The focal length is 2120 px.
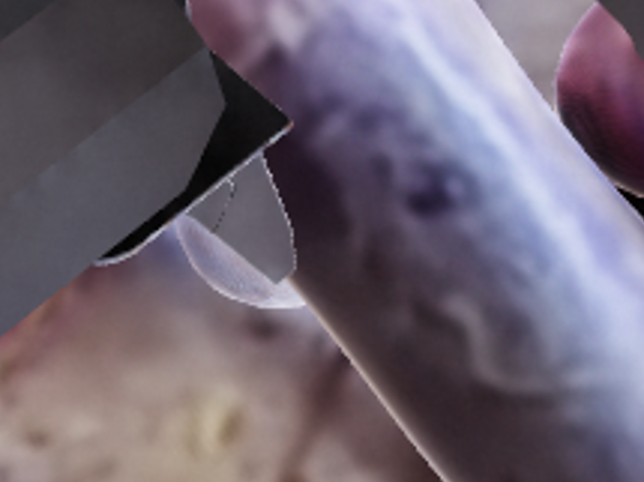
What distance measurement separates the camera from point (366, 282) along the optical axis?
38.8 centimetres

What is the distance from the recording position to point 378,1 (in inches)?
15.52

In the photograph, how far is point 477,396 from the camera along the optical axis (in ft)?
1.249

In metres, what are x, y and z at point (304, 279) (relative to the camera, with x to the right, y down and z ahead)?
(-0.003, 0.007, 0.398)

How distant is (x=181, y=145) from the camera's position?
0.224 m

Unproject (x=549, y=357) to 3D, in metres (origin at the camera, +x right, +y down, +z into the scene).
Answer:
(0.041, 0.021, 0.378)

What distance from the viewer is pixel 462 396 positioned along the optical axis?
1.254ft

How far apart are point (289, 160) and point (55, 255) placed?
0.172m

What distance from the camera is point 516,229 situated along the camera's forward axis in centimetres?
38.5

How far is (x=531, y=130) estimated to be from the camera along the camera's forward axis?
0.395 metres

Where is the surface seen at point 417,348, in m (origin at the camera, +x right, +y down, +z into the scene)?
(0.017, 0.020, 0.385)

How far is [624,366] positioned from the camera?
378 mm

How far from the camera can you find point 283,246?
297mm

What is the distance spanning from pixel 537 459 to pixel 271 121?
6.12 inches

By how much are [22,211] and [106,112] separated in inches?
0.51

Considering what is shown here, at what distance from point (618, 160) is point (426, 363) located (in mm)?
74
